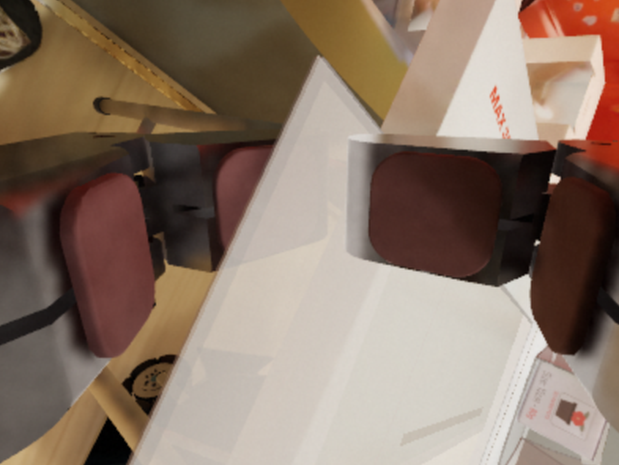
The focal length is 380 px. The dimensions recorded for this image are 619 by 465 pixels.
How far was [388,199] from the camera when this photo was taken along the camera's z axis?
0.316 feet

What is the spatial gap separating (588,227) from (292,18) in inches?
16.63

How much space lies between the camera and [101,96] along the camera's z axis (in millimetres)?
699

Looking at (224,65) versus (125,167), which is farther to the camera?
(224,65)

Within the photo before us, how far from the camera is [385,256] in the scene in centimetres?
10.2

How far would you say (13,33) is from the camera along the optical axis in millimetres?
554

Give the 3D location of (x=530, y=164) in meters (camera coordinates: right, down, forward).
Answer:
(0.050, -0.015, 0.083)

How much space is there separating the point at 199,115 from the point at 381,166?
43.4 cm

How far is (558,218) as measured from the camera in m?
0.068

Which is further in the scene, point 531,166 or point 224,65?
point 224,65

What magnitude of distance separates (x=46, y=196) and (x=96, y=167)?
13 millimetres

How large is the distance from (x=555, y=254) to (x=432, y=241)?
3.0 cm

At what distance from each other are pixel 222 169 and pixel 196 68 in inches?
26.08

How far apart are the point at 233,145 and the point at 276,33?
41.5 cm

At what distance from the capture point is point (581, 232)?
0.059 metres

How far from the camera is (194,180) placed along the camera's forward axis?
9.3 centimetres

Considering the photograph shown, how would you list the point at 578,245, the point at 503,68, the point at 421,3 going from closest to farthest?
the point at 578,245
the point at 503,68
the point at 421,3

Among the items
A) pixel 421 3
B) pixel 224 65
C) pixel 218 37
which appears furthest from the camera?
pixel 421 3

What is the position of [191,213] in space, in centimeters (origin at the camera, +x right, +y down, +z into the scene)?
(-3.0, -0.5, 10.0)

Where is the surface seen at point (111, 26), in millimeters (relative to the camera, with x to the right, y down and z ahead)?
(-334, -349, 667)

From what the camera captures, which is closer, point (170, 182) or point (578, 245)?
point (578, 245)

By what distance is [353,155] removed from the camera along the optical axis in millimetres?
102

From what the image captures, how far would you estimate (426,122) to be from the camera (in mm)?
179
